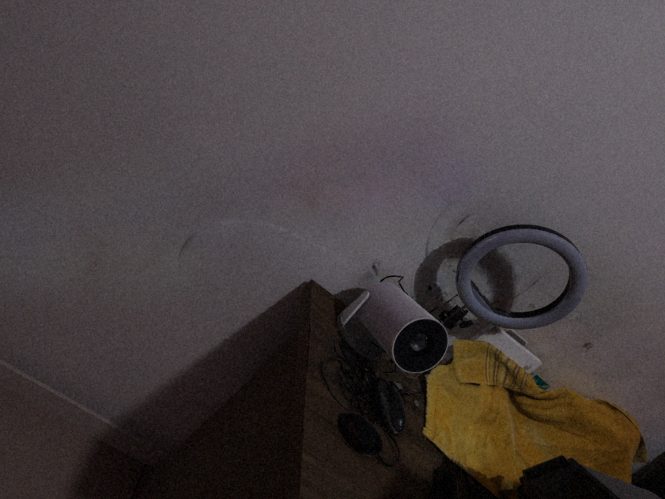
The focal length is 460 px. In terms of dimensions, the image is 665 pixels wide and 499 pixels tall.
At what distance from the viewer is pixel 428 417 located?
86.8 centimetres

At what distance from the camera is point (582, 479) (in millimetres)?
493

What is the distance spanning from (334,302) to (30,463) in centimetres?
79.4

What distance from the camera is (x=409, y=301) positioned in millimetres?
808

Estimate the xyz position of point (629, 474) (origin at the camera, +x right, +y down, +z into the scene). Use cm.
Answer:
(64.2, 48.7, 103.9)

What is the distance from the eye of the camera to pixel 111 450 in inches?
46.32

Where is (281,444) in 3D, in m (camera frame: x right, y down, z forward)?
(-0.084, 0.317, 0.751)

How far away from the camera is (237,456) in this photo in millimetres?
847

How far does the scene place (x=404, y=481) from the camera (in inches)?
27.07

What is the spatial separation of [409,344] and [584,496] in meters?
0.321

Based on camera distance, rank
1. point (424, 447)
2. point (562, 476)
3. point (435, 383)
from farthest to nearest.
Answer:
1. point (435, 383)
2. point (424, 447)
3. point (562, 476)

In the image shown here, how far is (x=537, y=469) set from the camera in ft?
2.113

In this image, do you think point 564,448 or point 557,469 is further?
point 564,448

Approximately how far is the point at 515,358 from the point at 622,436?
291 millimetres

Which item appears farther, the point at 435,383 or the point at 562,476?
the point at 435,383

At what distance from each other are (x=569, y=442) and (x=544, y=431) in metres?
0.052

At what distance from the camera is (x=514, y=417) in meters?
1.018
